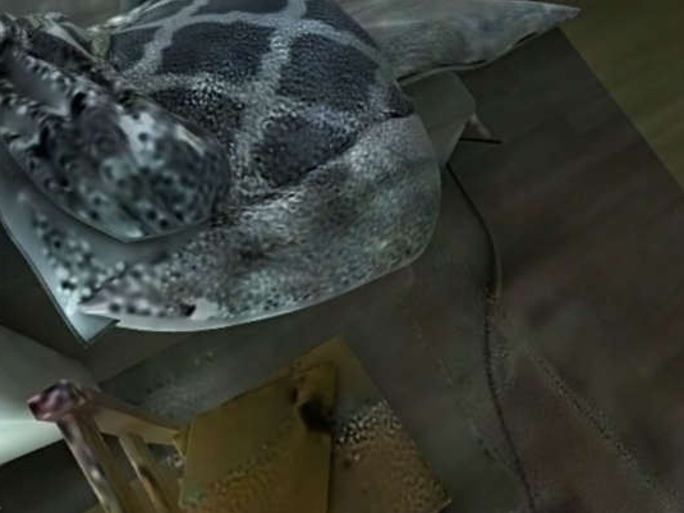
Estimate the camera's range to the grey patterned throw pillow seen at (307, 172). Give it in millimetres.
551 millimetres.

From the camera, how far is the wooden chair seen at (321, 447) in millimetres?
823 millimetres.

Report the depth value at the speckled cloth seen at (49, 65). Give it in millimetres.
503 millimetres.

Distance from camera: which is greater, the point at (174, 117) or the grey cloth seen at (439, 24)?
The grey cloth seen at (439, 24).

